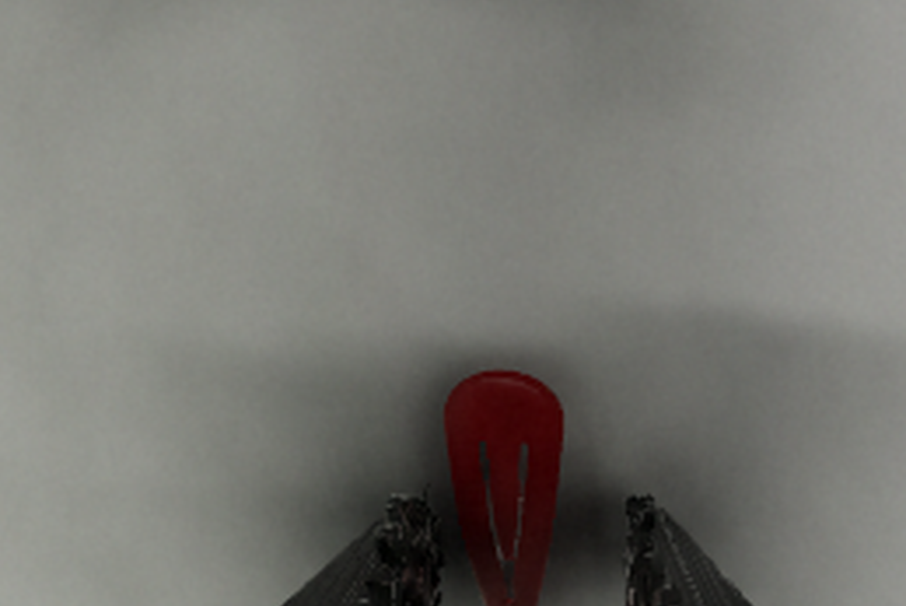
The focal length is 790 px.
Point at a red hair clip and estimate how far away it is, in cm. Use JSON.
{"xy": [515, 418], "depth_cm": 8.3}
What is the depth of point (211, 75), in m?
0.072
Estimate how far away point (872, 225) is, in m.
0.078
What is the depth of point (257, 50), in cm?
7.1
